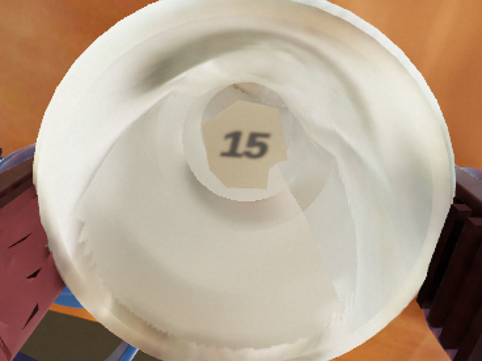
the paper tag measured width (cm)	2.7
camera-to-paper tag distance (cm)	11.2
